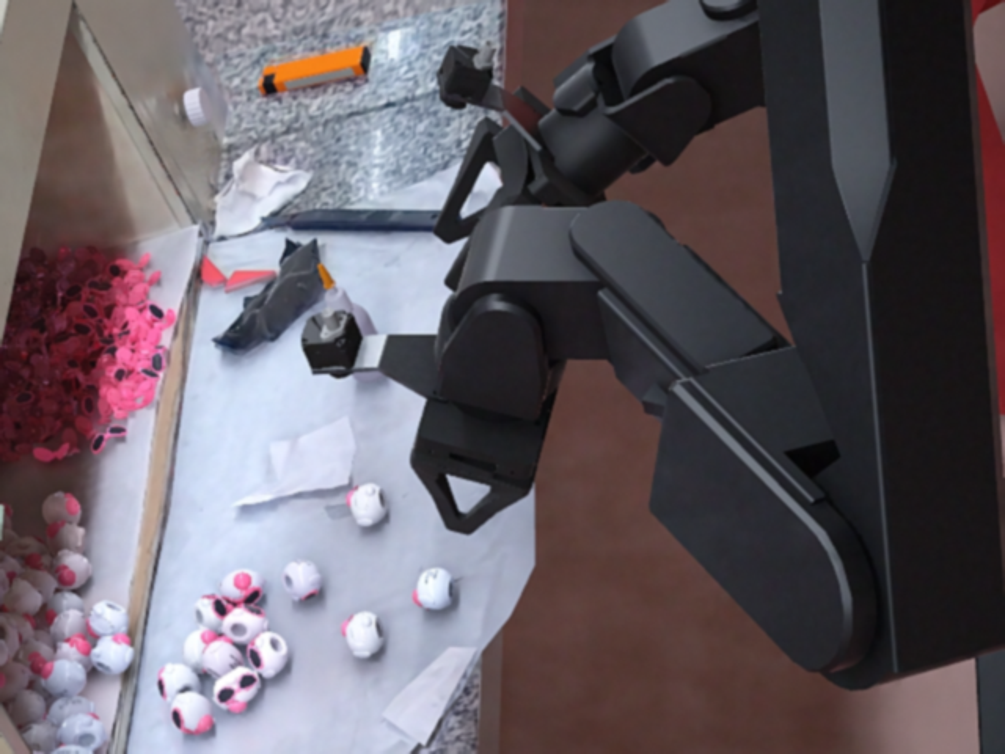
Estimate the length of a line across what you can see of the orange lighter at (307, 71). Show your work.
Real size ≈ 8.1 cm
Opposite edges: (259, 82), (370, 58)
Size in the image = √((370 − 259)² + (82 − 58)²) = 114 px
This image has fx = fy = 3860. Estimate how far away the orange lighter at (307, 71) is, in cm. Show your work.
Distance from the camera = focal length × real size / size in the image = 3860 × 8.1 / 114 = 274.3 cm
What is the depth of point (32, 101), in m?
2.327
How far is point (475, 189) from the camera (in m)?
2.492
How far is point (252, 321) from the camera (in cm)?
246.3
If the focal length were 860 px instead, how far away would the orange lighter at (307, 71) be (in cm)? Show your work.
Distance from the camera = focal length × real size / size in the image = 860 × 8.1 / 114 = 61.1 cm
